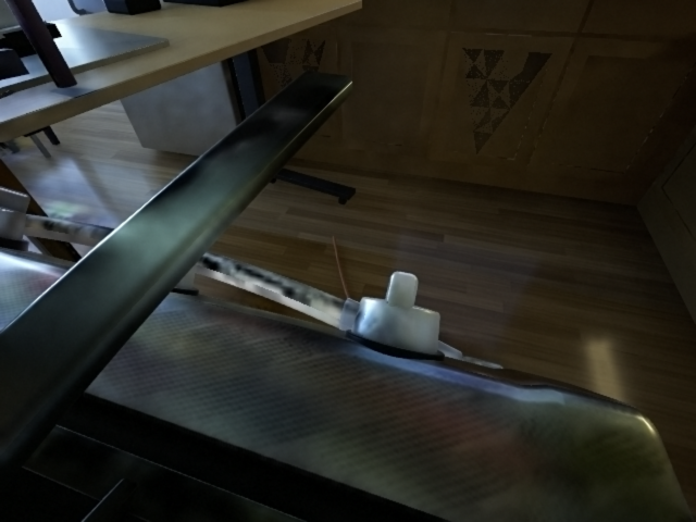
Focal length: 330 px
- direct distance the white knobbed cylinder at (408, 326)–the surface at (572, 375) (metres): 1.23
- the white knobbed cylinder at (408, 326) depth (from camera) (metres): 0.15
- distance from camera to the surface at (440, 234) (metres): 1.59
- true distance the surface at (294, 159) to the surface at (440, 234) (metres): 1.07
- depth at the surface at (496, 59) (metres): 1.46
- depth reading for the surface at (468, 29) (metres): 1.42
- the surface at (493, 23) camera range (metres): 1.37
